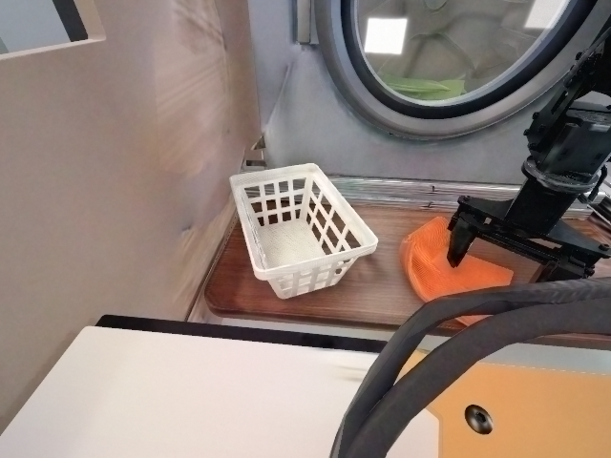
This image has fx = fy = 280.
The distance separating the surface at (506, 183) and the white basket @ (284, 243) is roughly 11 inches.
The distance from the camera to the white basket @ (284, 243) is 12 inches.
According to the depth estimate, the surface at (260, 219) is 13 inches from the camera.
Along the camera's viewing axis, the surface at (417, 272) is 11 inches out.
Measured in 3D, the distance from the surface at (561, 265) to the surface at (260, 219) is 11 inches.
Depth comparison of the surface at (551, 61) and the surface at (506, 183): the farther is the surface at (506, 183).
